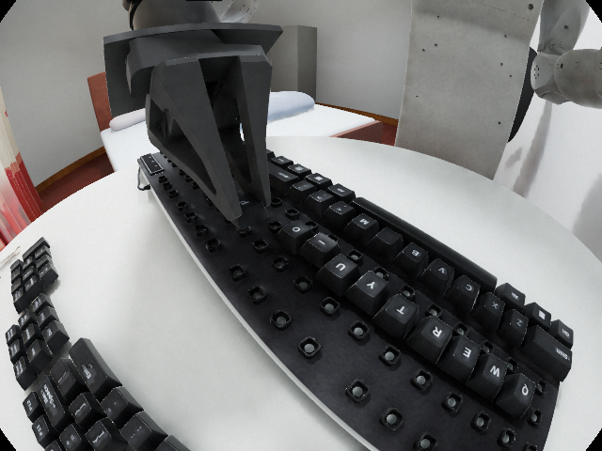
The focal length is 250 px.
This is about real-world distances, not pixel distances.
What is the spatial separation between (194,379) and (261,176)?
109 mm

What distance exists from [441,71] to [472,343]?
0.359m

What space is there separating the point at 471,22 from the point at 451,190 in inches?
10.06

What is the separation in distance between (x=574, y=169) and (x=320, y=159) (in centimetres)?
87.2

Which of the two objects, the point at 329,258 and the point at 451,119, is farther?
the point at 451,119

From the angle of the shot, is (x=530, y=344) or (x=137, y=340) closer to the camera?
(x=530, y=344)

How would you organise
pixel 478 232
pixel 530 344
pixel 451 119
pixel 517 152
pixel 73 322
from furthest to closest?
pixel 517 152 → pixel 451 119 → pixel 478 232 → pixel 73 322 → pixel 530 344

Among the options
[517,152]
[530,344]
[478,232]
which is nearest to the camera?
[530,344]

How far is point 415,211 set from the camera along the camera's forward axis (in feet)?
0.674

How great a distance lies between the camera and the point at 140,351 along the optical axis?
0.107 m

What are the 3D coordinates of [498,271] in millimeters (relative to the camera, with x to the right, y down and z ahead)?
(153, 35, 150)

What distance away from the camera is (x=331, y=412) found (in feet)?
0.261

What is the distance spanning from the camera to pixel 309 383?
8.8 centimetres

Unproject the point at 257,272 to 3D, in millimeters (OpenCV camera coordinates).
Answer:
(-24, 26, 136)

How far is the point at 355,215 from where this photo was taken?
0.168 m

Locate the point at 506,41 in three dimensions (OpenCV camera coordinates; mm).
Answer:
(283, -253, 193)

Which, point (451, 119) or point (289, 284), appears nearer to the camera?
point (289, 284)

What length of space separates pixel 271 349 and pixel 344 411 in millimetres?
42

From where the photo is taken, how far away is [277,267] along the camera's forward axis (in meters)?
0.135

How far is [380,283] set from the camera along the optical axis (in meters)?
0.116

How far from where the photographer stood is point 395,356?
98 mm

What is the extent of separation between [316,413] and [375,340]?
44 millimetres

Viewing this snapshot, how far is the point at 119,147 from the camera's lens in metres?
1.251
